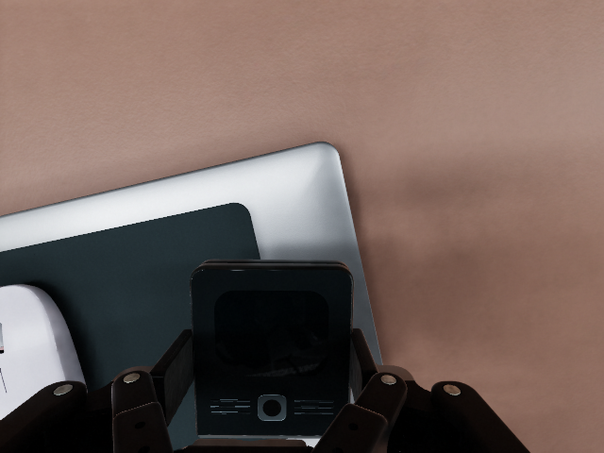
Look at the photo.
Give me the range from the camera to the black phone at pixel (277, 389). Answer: 14.6 centimetres
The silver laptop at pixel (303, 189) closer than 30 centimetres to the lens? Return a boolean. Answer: True
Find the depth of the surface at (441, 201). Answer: 21.5 centimetres
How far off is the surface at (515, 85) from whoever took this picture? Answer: 20.5 centimetres
